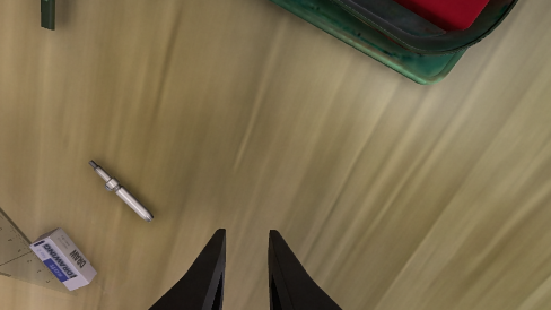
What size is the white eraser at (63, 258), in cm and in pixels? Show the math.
Real size ≈ 4.5 cm
Edges: (42, 234), (86, 284)
Size in the image = sqrt((86 - 42)^2 + (284 - 234)^2) = 67 px
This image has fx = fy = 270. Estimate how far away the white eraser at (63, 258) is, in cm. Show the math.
Depth = focal length * real size / size in the image = 270 * 4.5 / 67 = 18.1 cm
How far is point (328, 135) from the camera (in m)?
0.146
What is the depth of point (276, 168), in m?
0.155
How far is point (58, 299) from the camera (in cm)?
20.4
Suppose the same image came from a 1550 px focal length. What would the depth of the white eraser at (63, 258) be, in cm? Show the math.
Depth = focal length * real size / size in the image = 1550 * 4.5 / 67 = 104.1 cm
